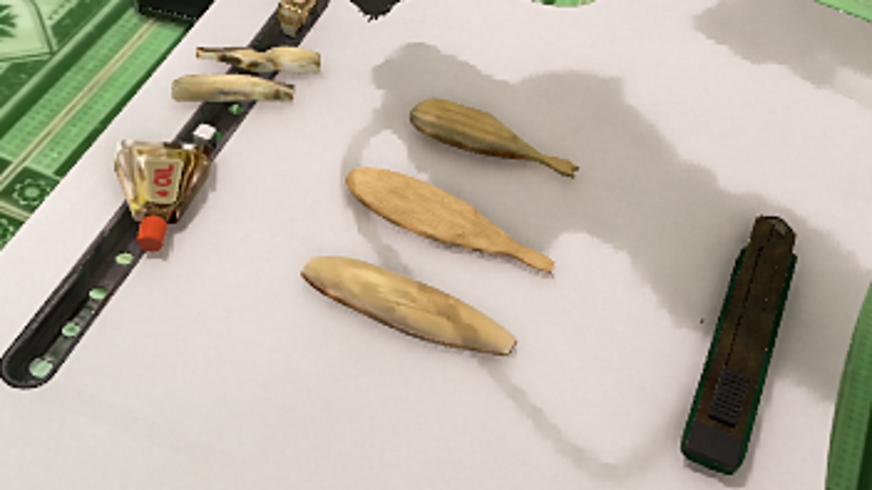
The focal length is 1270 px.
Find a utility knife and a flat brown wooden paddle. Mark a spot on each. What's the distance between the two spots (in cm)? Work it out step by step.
Utility knife: pixel (719, 416), depth ≈ 55.0 cm
Flat brown wooden paddle: pixel (381, 195), depth ≈ 60.4 cm
Offset in the image plane ≈ 18.1 cm
Depth offset = 60.4 - 55.0 = 5.4 cm
Straight-line distance = √(offset in the image plane² + depth offset²) = √(18.1² + 5.4²) = 18.9 cm
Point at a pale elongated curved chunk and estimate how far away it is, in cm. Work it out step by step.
Location: (197, 83)
Edges: (172, 88), (295, 88)
Span in the image = 295 - 172 = 123 px
Real span ≈ 5.9 cm
Distance from the camera = focal length × real span / span in the image = 1270 × 5.9 / 123 = 60.9 cm
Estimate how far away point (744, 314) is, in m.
0.598
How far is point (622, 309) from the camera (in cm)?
59.9
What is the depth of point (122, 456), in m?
0.496
